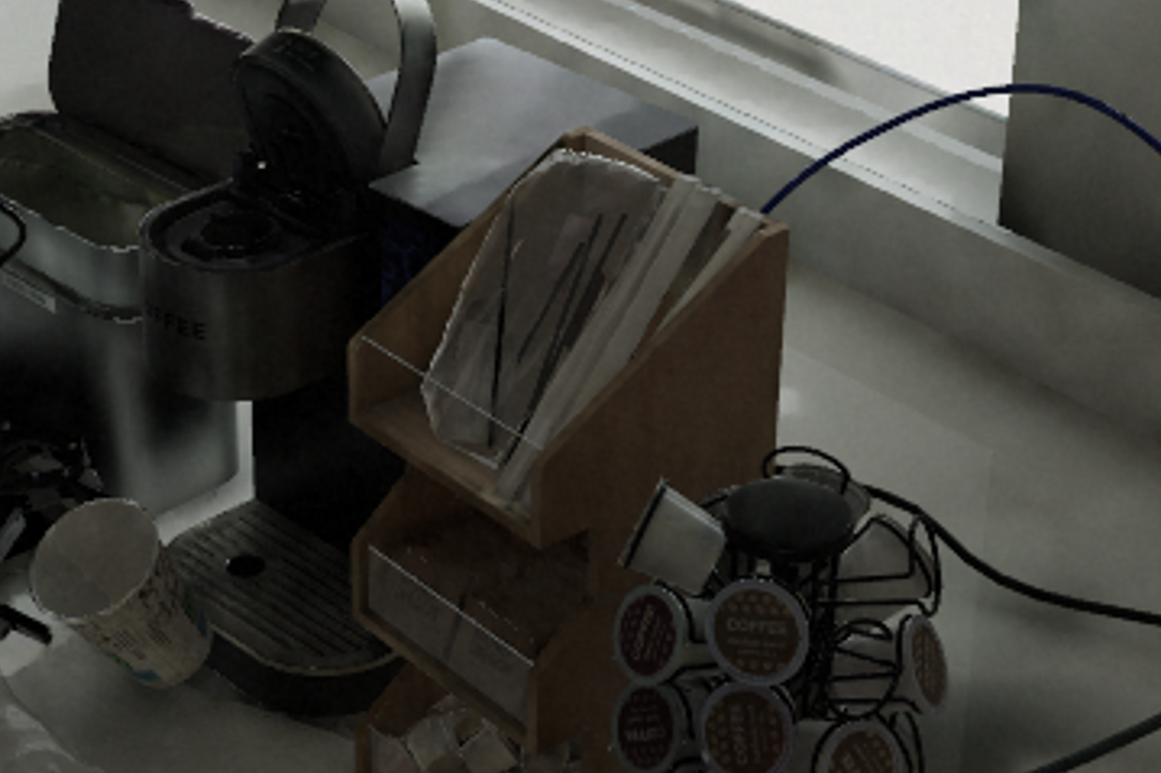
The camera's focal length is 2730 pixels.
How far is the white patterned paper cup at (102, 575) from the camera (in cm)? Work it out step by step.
Actual size ~ 13.2 cm
Edges: (68, 511), (162, 688)
Apparent size = sqrt((162 - 68)**2 + (688 - 511)**2) = 200 px
Depth = focal length * actual size / apparent size = 2730 * 13.2 / 200 = 180.2 cm
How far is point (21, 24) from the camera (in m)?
2.764
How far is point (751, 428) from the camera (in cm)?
152.1
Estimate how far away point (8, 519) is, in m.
1.738
